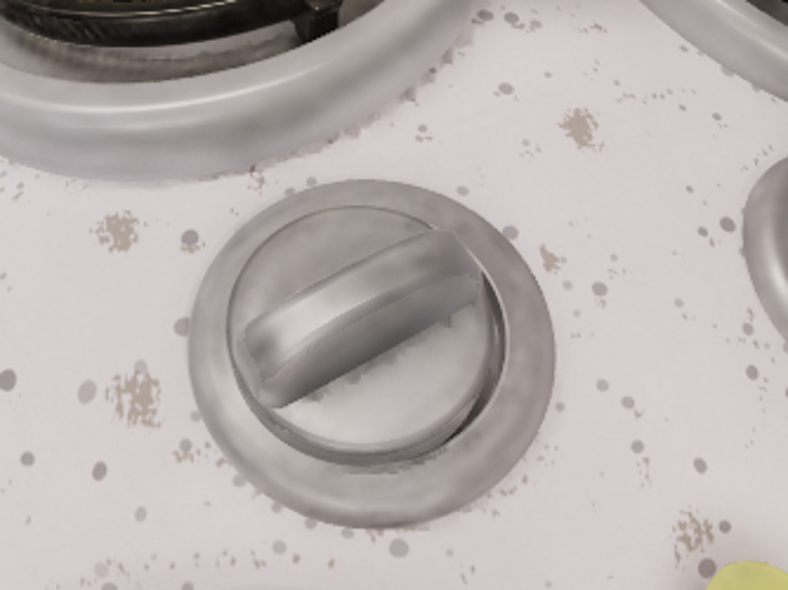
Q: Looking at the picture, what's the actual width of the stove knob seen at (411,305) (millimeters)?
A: approximately 35 millimeters
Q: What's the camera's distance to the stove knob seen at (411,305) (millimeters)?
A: approximately 81 millimeters
